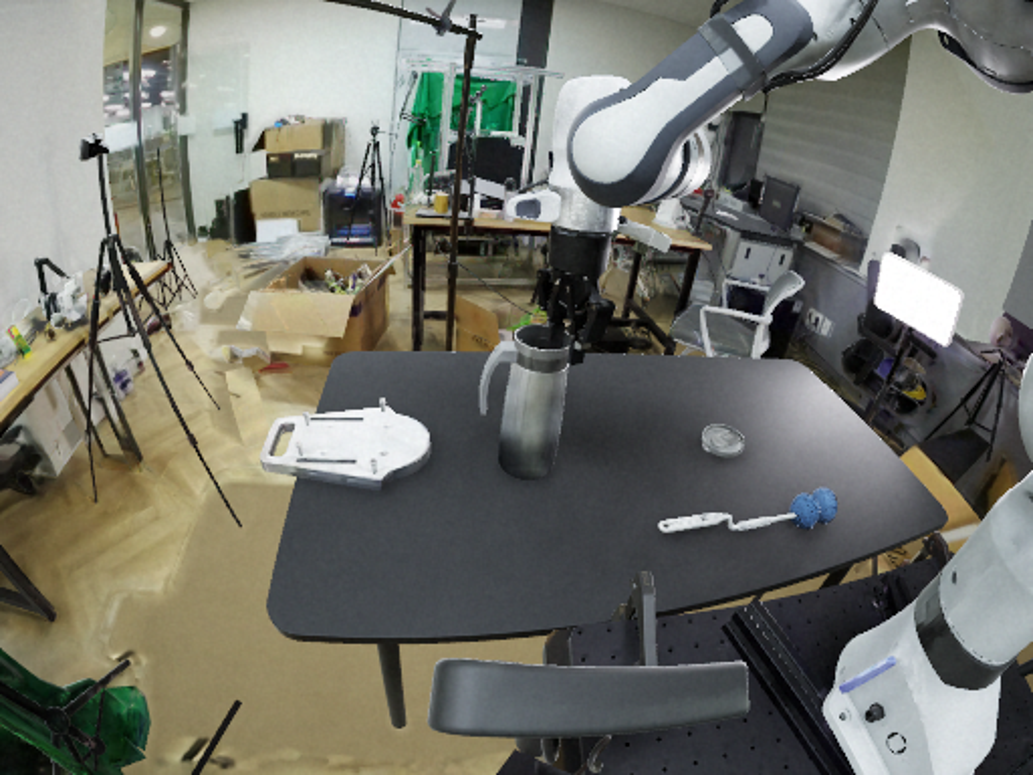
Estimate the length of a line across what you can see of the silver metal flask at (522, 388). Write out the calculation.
Physical size ≈ 23.5 cm
Endpoints: (514, 476), (529, 324)
Size in pixels = sqrt((529 - 514)^2 + (476 - 324)^2) = 153 px
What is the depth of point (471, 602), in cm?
53.9
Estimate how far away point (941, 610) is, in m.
0.23
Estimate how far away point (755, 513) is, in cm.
70.5
